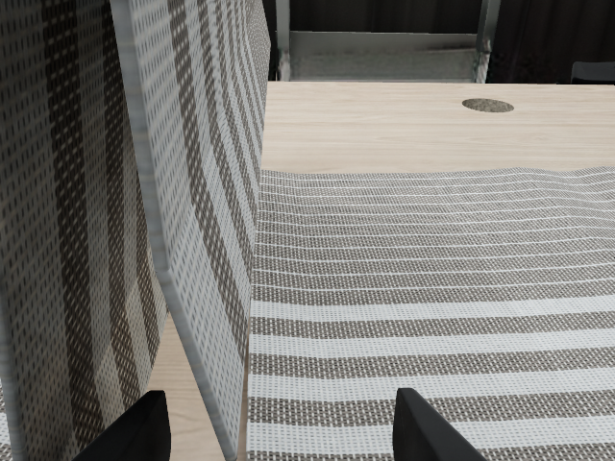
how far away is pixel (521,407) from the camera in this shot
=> Approx. 0.197m
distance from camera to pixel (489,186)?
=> Approx. 0.363m
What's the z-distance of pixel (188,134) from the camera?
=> Approx. 0.071m
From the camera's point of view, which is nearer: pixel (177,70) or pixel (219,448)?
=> Pixel (177,70)
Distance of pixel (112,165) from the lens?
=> Approx. 0.097m
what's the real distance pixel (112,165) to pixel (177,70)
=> Approx. 0.038m
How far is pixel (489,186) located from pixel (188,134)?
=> Approx. 0.321m
